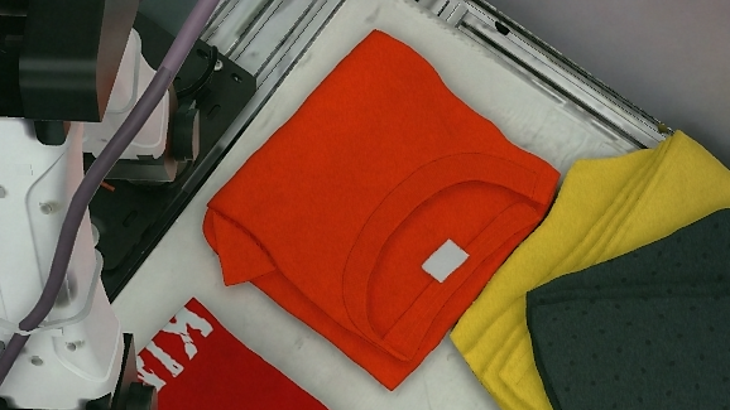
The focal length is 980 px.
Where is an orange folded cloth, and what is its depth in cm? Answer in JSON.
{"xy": [369, 146], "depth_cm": 79.9}
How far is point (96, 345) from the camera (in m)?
0.487
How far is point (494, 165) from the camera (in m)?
0.796
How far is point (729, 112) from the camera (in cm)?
78.8
